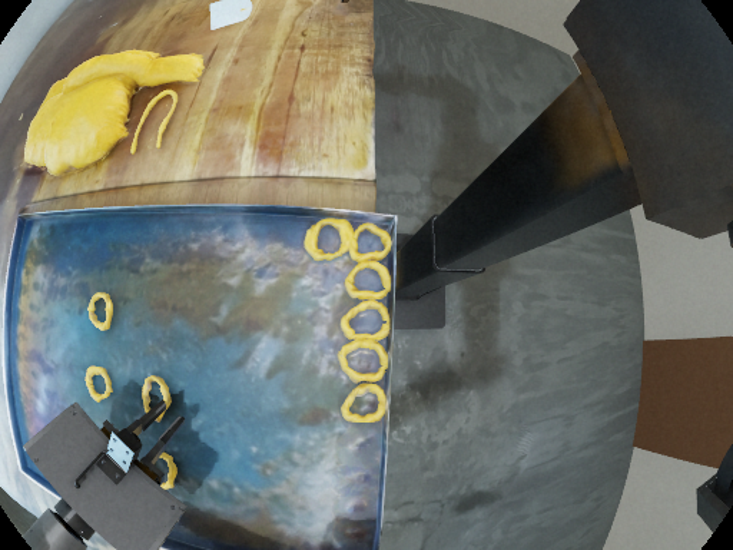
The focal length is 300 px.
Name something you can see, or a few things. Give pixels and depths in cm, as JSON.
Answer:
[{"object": "yellow dough ring", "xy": [340, 224], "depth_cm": 37.7}, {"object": "white dough scraper", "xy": [239, 7], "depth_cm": 44.0}]

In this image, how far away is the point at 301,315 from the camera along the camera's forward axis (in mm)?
358

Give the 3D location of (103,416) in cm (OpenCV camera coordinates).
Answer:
(-39.7, 21.3, 28.9)

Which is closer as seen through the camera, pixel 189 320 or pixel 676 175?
pixel 676 175

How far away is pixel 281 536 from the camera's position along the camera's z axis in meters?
0.299

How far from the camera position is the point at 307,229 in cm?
37.6

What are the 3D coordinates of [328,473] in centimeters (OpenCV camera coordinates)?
(-4.9, 25.8, 32.7)

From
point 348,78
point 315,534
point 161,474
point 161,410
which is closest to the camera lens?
point 161,474

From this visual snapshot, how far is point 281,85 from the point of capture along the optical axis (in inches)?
16.30

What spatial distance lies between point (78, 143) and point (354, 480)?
0.691 metres

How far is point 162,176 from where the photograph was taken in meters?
0.364

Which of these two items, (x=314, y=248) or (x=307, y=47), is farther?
(x=307, y=47)

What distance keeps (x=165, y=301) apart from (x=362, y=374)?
278 millimetres

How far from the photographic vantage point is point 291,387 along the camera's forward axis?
1.121ft

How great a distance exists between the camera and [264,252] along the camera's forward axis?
0.364 metres

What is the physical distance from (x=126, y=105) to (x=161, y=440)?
0.545 m

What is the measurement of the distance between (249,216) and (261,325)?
14.3 centimetres

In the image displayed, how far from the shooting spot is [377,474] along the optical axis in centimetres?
33.4
